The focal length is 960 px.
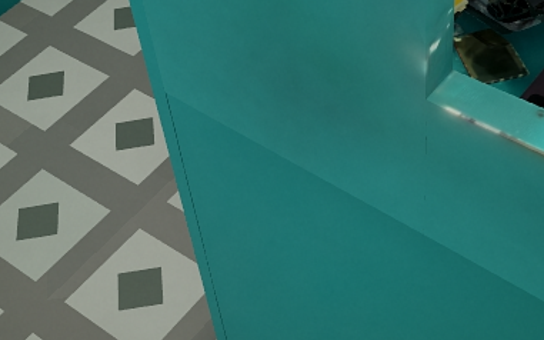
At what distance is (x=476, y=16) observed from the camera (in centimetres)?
83.6

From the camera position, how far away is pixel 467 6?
0.84 metres

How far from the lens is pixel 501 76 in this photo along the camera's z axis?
79.7cm

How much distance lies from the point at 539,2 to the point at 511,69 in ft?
0.24

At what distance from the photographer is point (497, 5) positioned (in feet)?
2.58

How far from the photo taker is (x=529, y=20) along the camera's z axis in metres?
0.81

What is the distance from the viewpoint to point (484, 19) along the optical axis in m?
0.83

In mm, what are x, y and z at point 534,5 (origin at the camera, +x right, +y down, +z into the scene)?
(202, -127, 744)

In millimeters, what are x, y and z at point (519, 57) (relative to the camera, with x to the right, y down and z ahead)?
(207, -94, 810)

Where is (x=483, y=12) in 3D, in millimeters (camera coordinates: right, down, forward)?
(182, -136, 829)

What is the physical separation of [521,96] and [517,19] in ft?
0.21

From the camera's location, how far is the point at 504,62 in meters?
0.81

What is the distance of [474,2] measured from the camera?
2.730ft

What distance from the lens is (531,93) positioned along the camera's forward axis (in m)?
0.77

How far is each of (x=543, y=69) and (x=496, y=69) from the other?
37 mm
